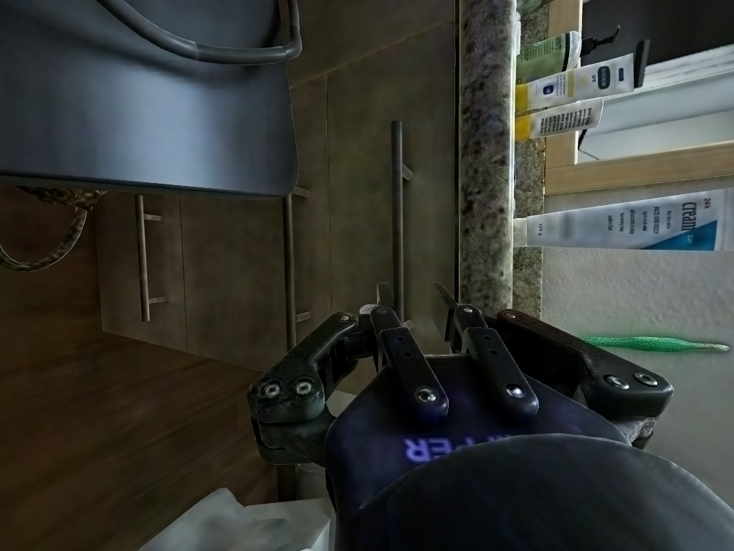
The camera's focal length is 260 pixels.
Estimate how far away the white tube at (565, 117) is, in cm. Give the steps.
Physical size ≈ 4.0 cm
Edge pixels: (563, 105), (569, 132)
Size in pixels = √((569 - 563)² + (132 - 105)²) = 28 px
Distance from the camera = focal length · physical size / size in pixels = 260 · 4.0 / 28 = 37.1 cm
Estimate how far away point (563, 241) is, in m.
0.31
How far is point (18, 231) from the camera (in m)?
0.52
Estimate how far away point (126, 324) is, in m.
0.53
